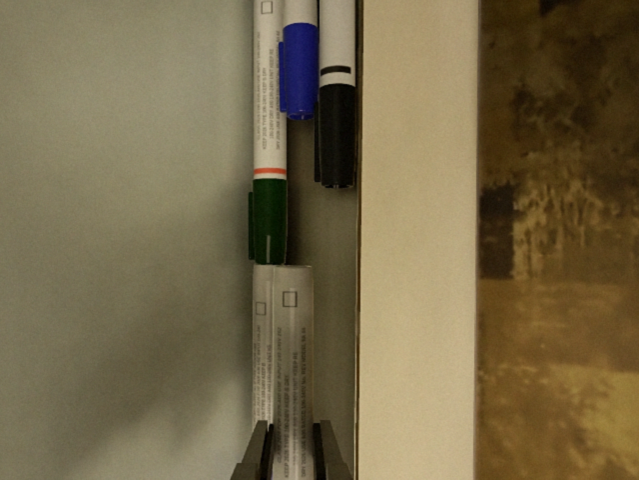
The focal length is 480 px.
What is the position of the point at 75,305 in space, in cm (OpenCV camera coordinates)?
(-8.0, 2.1, 15.4)

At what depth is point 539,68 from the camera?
0.940 metres

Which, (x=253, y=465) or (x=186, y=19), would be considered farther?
(x=186, y=19)

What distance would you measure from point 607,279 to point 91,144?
948 mm

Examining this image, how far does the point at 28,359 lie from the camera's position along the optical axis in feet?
0.460

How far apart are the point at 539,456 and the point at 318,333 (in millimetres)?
893

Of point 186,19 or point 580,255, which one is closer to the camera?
point 186,19

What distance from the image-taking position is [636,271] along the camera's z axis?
34.28 inches

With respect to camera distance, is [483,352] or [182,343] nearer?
[182,343]

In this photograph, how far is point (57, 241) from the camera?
5.83 inches

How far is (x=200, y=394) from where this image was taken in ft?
0.691

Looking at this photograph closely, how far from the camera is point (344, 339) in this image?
9.10 inches

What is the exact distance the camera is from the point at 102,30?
0.163 meters

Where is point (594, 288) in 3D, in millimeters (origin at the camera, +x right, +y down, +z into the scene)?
(500, 88, 898)

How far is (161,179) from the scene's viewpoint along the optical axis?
18.8 cm

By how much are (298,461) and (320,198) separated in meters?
0.118

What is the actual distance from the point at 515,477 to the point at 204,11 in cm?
102.8
